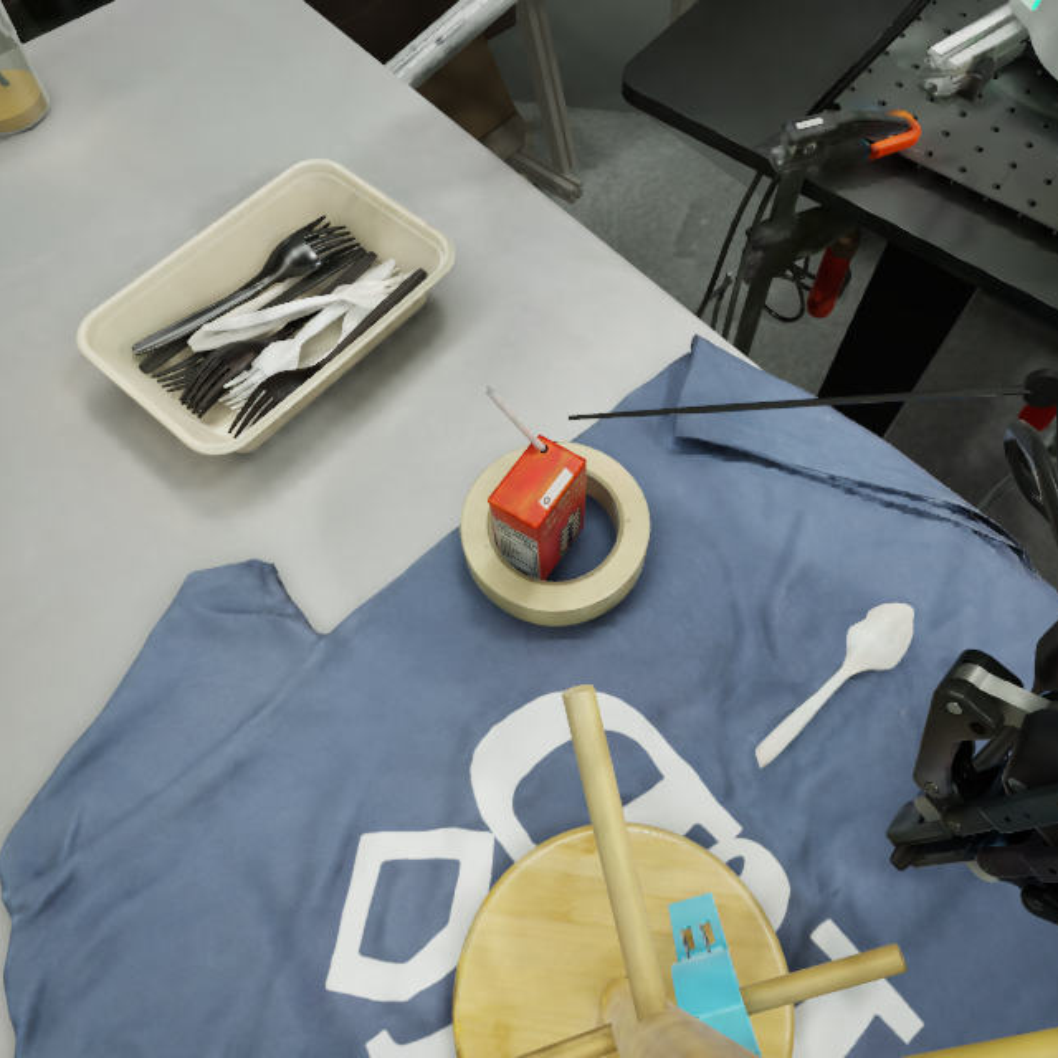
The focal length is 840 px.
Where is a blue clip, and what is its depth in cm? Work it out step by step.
Location: (713, 1000)
Edges: (674, 993), (735, 974)
Apparent size = sqrt((735 - 674)^2 + (993 - 974)^2) = 64 px
Real size ≈ 2.2 cm
Distance = focal length * real size / apparent size = 840 * 2.2 / 64 = 28.9 cm
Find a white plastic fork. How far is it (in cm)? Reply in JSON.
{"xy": [361, 298], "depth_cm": 58.9}
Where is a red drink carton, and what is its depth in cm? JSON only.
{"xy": [531, 501], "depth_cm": 43.9}
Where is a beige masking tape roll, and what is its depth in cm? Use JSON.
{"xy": [475, 524], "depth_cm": 50.0}
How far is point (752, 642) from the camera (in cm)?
49.1
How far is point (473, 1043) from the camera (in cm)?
39.5
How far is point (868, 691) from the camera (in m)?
0.481
